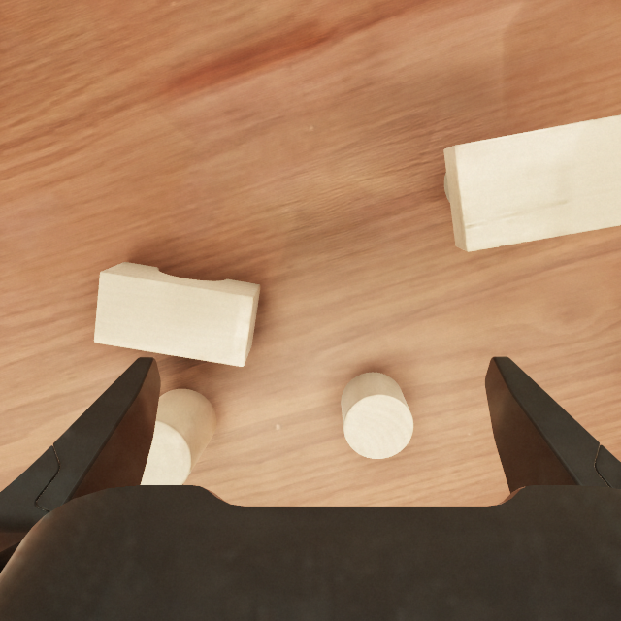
aligned with the small wooden cylinder at (367, 429) within 3.9 cm? Answer in JSON.
Answer: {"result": false}
How far across, left or right, is the wooden flat block at (504, 170) from the jaws, in cm? Answer in JSON. Count right as positive.
Answer: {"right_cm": 4.9}
How far from the tips of my gripper is the wooden arch block at (185, 307), in cm? Answer in JSON.
Answer: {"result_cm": 9.2}
How far should I advance the hand so its fingertips are level with pixel (535, 352), in cm? Answer in JSON.
Answer: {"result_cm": 7.9}
Along the line the hand is pointing, how far ahead of the fingertips does the small wooden cylinder at (367, 429) lie, in cm? Answer in JSON.
Answer: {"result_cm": 4.2}
